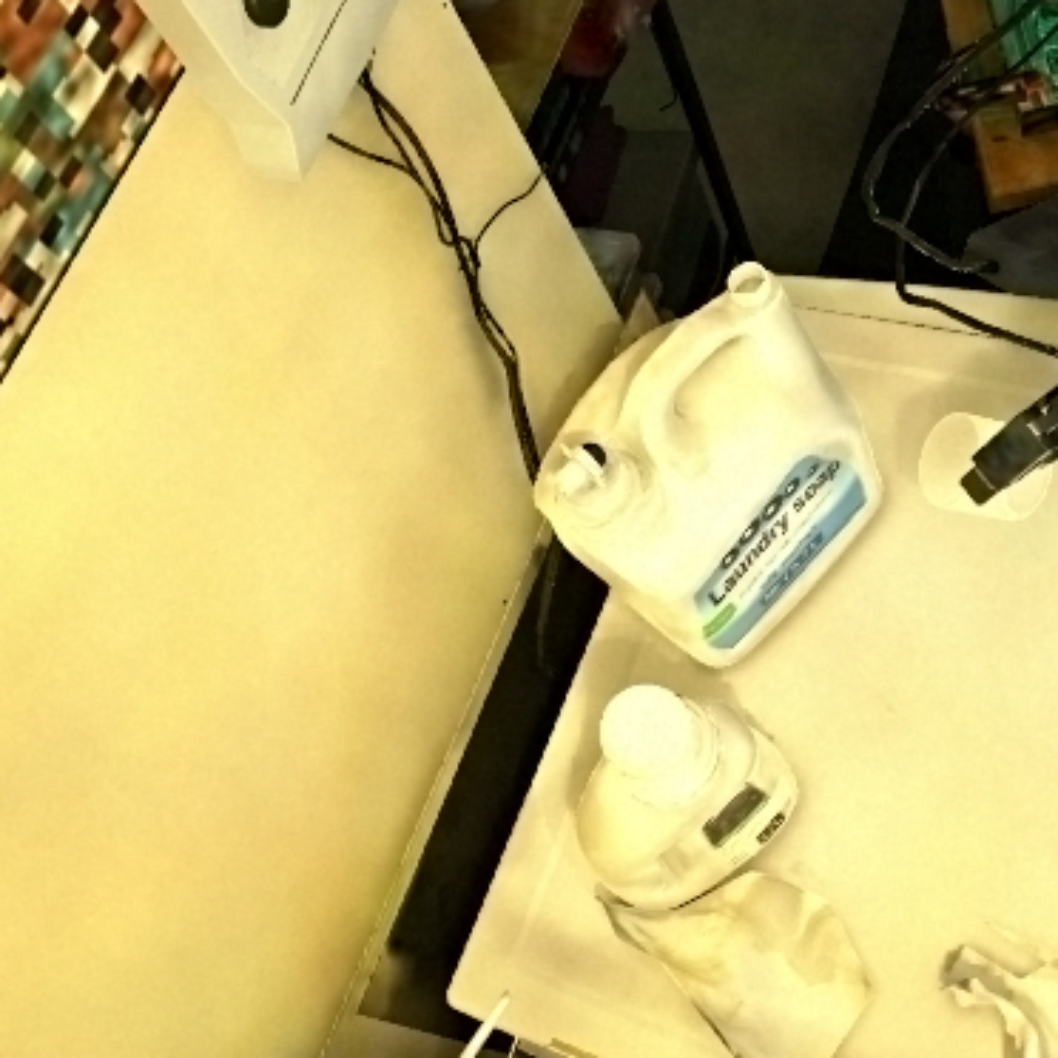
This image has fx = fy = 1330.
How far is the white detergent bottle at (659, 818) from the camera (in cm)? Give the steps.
Real size ~ 15.3 cm
Opposite edges: (588, 863), (776, 748)
Apparent size = sqrt((776 - 588)**2 + (863 - 748)**2) = 220 px
Depth = focal length * real size / apparent size = 1330 * 15.3 / 220 = 92.5 cm
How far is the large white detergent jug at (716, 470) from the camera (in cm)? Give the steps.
Real size ~ 22.2 cm
Opposite edges: (606, 581), (824, 363)
Apparent size = sqrt((824 - 606)**2 + (581 - 363)**2) = 308 px
Depth = focal length * real size / apparent size = 1330 * 22.2 / 308 = 95.9 cm
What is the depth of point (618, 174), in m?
2.037
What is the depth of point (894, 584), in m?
1.031
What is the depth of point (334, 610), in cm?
95.4
